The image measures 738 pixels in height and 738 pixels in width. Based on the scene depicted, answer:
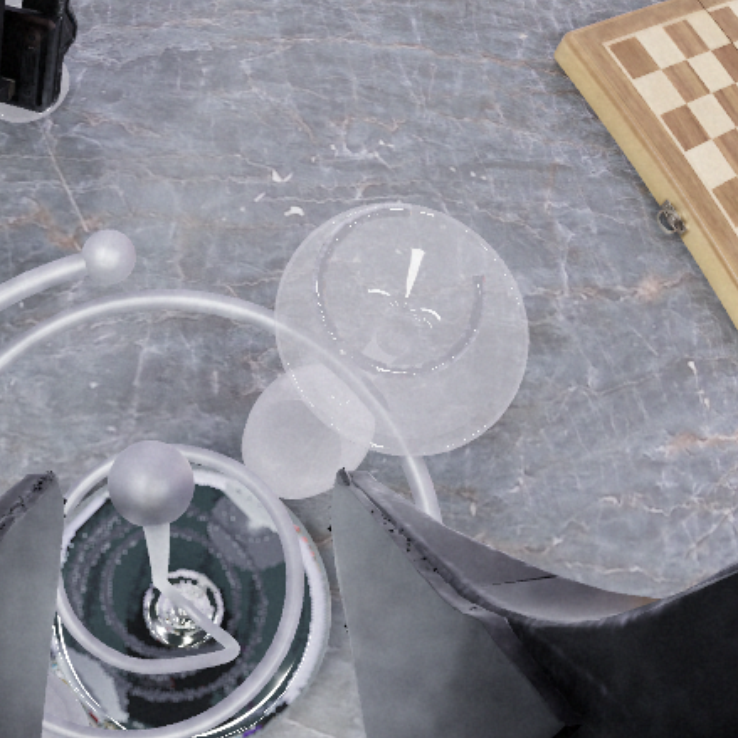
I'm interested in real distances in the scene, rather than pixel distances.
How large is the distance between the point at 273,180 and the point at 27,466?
21.9 cm

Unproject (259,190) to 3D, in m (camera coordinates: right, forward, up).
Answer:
(-0.063, 0.492, 0.105)

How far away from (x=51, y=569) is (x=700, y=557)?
17.46 inches

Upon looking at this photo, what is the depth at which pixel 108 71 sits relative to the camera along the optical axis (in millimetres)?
496

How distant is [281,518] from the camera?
27.2 centimetres

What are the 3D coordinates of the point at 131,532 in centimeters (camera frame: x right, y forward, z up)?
(-11.4, 39.7, -8.0)

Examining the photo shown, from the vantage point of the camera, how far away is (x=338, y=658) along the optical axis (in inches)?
16.66

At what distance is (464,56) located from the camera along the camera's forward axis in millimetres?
556

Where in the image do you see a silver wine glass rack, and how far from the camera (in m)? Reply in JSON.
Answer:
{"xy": [210, 582], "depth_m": 0.398}

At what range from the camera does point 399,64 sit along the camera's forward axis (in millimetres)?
542

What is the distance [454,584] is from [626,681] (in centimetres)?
3.7

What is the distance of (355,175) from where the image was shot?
1.668 ft

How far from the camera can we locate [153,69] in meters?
0.503

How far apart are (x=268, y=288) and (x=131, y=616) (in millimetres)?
195

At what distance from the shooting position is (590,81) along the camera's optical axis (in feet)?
1.812

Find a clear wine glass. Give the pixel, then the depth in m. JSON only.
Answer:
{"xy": [389, 300], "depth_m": 0.222}
